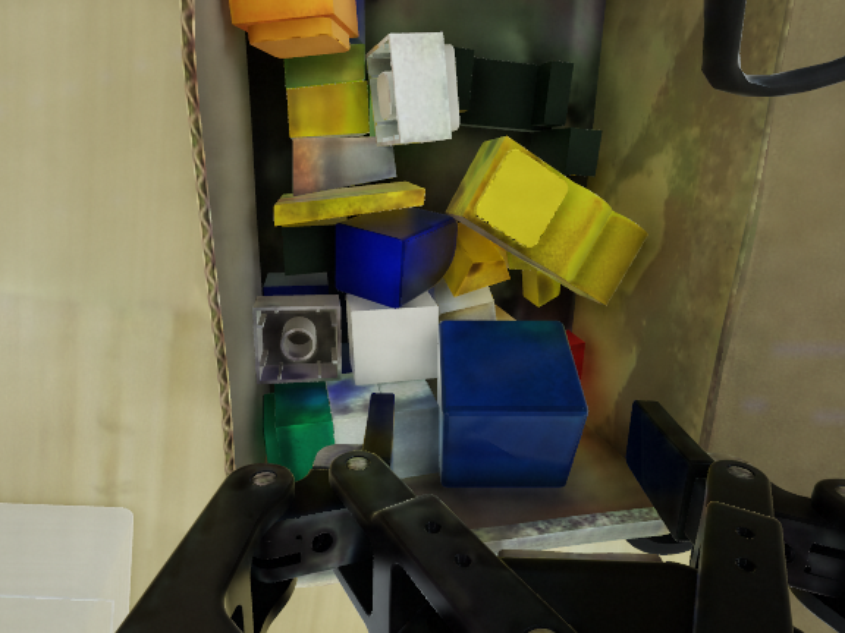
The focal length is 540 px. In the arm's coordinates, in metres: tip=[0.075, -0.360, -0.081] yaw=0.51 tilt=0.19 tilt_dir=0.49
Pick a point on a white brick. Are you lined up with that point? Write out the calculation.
White brick: pixel (404, 115)
Spot straight below the gripper: (493, 392)
Gap right in the picture: about -0.029 m
Gap up in the picture: about 0.089 m
Picture right, in the arm's axes = (cos(yaw), sin(yaw)) = (cos(0.51), sin(0.51)) = (0.873, 0.488)
Picture up, in the arm's axes = (-sin(yaw), cos(yaw)) = (-0.488, 0.873)
Move = gap right * picture right + gap up * picture up = -0.029 * (0.873, 0.488) + 0.089 * (-0.488, 0.873) = (-0.069, 0.064) m
Target = tip + move = (0.075, -0.360) + (-0.069, 0.064) = (0.006, -0.296) m
Distance to move = sqrt((-0.069)^2 + 0.064^2) = 0.094 m
Lined up (within 0.02 m)? 0.094 >= 0.02, so no
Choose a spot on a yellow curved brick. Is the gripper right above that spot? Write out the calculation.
Yellow curved brick: pixel (511, 183)
Spot straight below the gripper: (493, 392)
Gap right in the picture: about 0.009 m
Gap up in the picture: about 0.068 m
Picture right, in the arm's axes = (cos(yaw), sin(yaw)) = (cos(0.51), sin(0.51)) = (0.873, 0.488)
Picture up, in the arm's axes = (-sin(yaw), cos(yaw)) = (-0.488, 0.873)
Move = gap right * picture right + gap up * picture up = 0.009 * (0.873, 0.488) + 0.068 * (-0.488, 0.873) = (-0.025, 0.064) m
Target = tip + move = (0.075, -0.360) + (-0.025, 0.064) = (0.050, -0.296) m
Distance to move = sqrt((-0.025)^2 + 0.064^2) = 0.069 m
Lined up (within 0.02 m)? 0.069 >= 0.02, so no
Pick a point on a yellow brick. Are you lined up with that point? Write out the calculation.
Yellow brick: pixel (327, 113)
Spot straight below the gripper: (493, 392)
Gap right in the picture: about -0.053 m
Gap up in the picture: about 0.090 m
Picture right, in the arm's axes = (cos(yaw), sin(yaw)) = (cos(0.51), sin(0.51)) = (0.873, 0.488)
Picture up, in the arm's axes = (-sin(yaw), cos(yaw)) = (-0.488, 0.873)
Move = gap right * picture right + gap up * picture up = -0.053 * (0.873, 0.488) + 0.090 * (-0.488, 0.873) = (-0.090, 0.053) m
Target = tip + move = (0.075, -0.360) + (-0.090, 0.053) = (-0.015, -0.307) m
Distance to move = sqrt((-0.090)^2 + 0.053^2) = 0.104 m
Lined up (within 0.02 m)? 0.104 >= 0.02, so no
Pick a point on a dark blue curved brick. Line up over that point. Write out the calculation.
Dark blue curved brick: pixel (388, 248)
Spot straight below the gripper: (493, 392)
Gap right in the picture: about -0.032 m
Gap up in the picture: about 0.043 m
Picture right, in the arm's axes = (cos(yaw), sin(yaw)) = (cos(0.51), sin(0.51)) = (0.873, 0.488)
Picture up, in the arm's axes = (-sin(yaw), cos(yaw)) = (-0.488, 0.873)
Move = gap right * picture right + gap up * picture up = -0.032 * (0.873, 0.488) + 0.043 * (-0.488, 0.873) = (-0.049, 0.022) m
Target = tip + move = (0.075, -0.360) + (-0.049, 0.022) = (0.026, -0.338) m
Distance to move = sqrt((-0.049)^2 + 0.022^2) = 0.054 m
Lined up before the move (within 0.02 m)? 0.054 >= 0.02, so no
